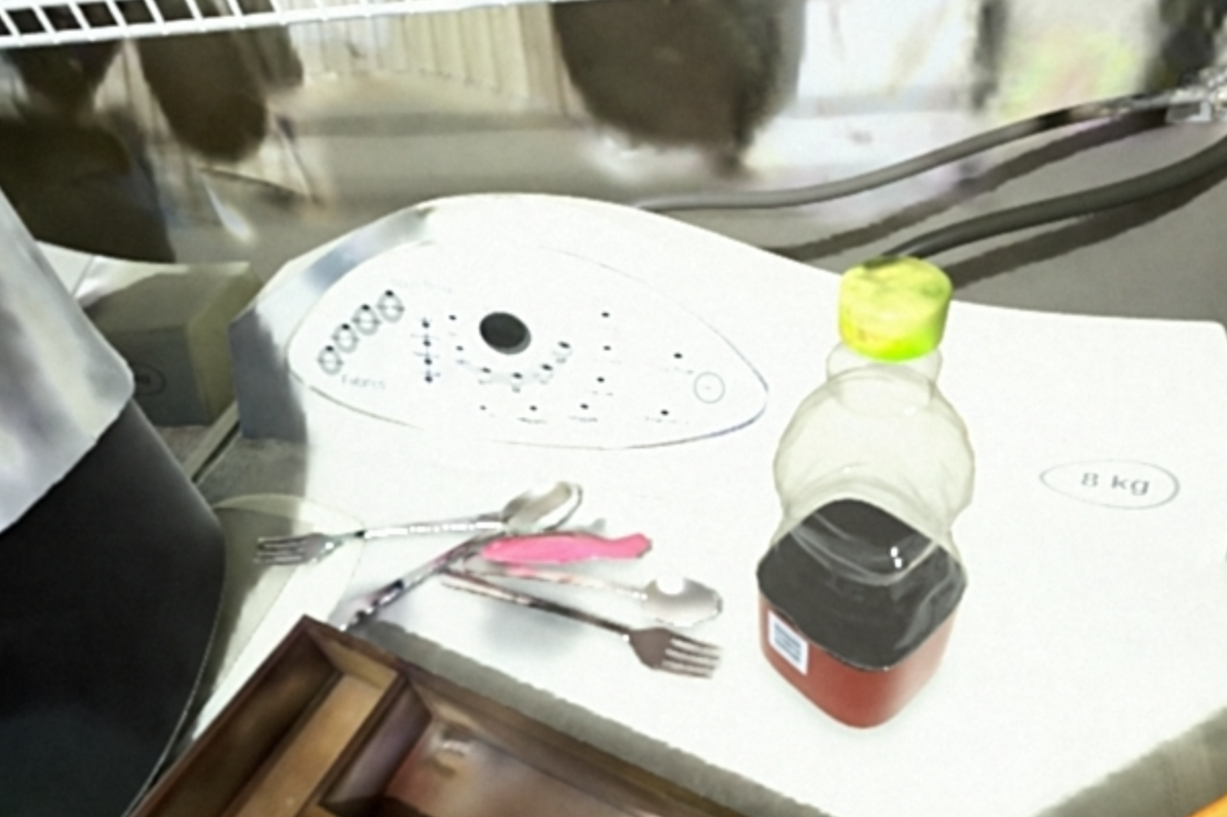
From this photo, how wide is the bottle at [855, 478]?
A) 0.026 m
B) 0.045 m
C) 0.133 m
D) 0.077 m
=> D) 0.077 m
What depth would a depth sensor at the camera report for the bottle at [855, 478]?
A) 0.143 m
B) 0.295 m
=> B) 0.295 m
